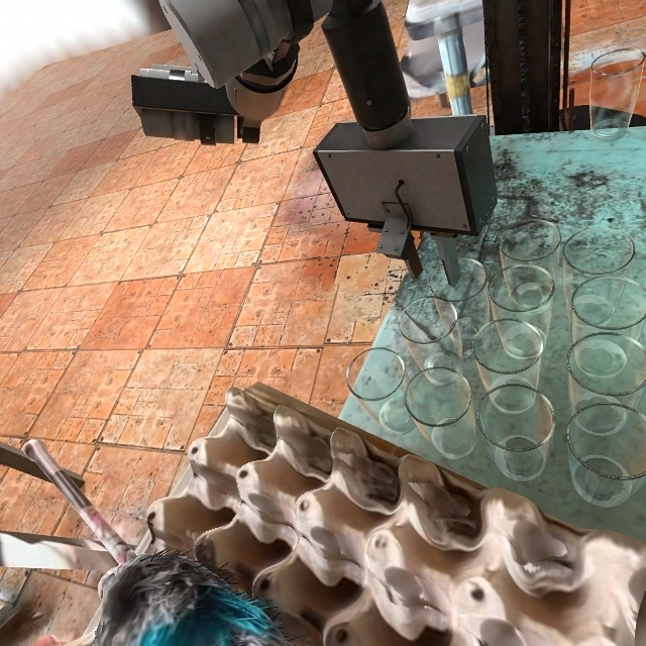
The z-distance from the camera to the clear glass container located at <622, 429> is 37.1 cm.
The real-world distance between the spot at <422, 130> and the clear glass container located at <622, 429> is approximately 29.6 cm.
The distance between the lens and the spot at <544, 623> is 19.5 cm.
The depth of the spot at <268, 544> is 27.8 cm.
